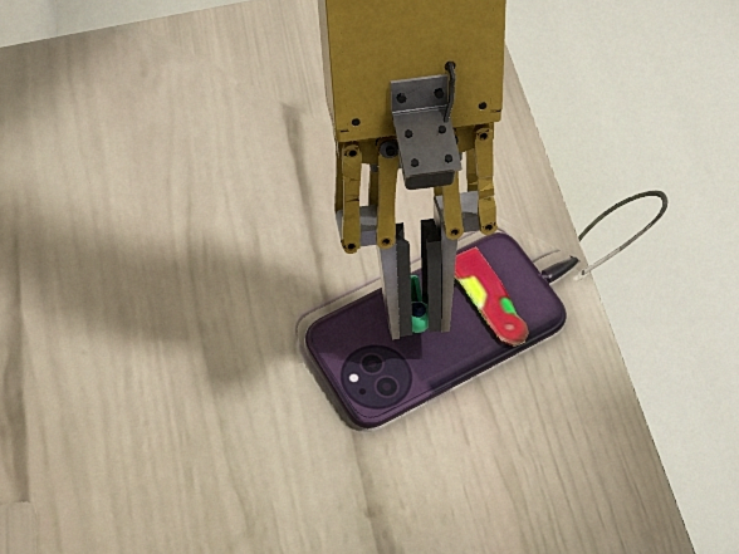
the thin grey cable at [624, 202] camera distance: 32 inches.
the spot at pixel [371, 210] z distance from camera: 24 inches.
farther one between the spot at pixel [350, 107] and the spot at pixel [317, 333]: The spot at pixel [317, 333].
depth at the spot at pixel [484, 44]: 21 inches.
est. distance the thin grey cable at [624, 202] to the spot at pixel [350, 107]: 13 inches.
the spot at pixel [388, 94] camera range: 21 inches.
